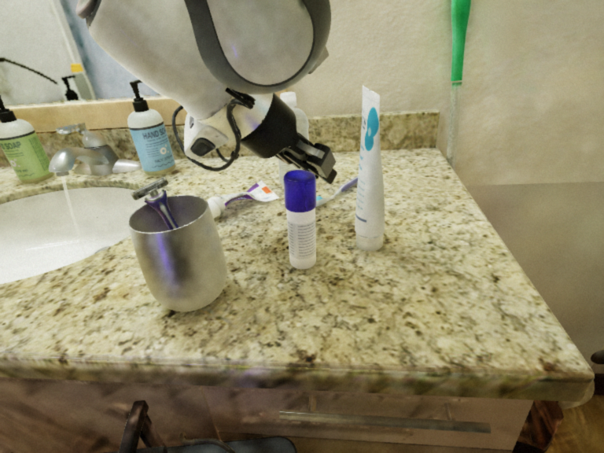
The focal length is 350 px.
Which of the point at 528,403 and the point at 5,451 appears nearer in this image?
the point at 528,403

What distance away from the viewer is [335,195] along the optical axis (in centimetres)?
58.1

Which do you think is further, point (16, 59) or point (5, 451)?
point (16, 59)

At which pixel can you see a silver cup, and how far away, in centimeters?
[199, 277], 35.0 centimeters

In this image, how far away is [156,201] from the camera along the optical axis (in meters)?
0.367

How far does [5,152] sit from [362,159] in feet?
2.478

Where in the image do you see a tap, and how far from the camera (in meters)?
(88, 135), 0.731 meters

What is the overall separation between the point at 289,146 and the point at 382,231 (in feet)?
0.519

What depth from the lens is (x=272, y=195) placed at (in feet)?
1.984

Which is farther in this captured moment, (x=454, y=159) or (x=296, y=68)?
(x=454, y=159)

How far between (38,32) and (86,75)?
0.113m

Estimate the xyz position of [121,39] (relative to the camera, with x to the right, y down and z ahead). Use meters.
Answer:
(-0.148, -0.154, 0.288)

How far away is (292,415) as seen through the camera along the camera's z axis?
0.362 meters

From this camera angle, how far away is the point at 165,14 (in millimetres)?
290

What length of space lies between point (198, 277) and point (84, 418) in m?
0.297

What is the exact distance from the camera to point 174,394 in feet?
1.352

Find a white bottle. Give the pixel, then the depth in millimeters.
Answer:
[297,247], 412 millimeters

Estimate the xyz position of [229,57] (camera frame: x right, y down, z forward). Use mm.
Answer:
(-50, -117, 242)

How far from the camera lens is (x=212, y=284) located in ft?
1.199

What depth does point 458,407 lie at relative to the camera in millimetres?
370
